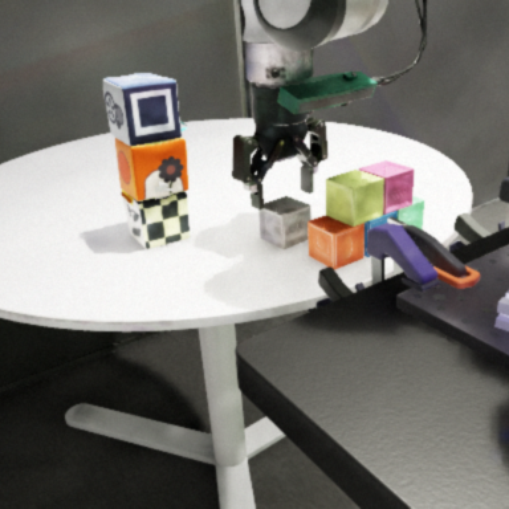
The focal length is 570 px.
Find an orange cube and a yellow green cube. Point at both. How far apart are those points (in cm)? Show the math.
Orange cube: pixel (333, 248), depth: about 72.9 cm
Yellow green cube: pixel (353, 191), depth: about 71.1 cm
Offset in the image plane: about 7.4 cm
Depth offset = 72.9 - 71.1 = 1.8 cm
Straight-line distance = sqrt(offset in the image plane^2 + depth offset^2) = sqrt(7.4^2 + 1.8^2) = 7.6 cm
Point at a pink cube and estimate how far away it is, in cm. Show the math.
Location: (400, 187)
Edge pixels: (383, 160), (400, 209)
Span in the image = sqrt((400 - 383)^2 + (209 - 160)^2) = 52 px
Real span: about 7.5 cm
Depth = focal length * real span / span in the image = 570 * 7.5 / 52 = 82.2 cm
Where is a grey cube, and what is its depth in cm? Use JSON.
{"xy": [288, 228], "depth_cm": 80.3}
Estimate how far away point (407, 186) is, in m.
0.774
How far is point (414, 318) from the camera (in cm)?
48.1
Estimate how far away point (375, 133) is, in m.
1.338
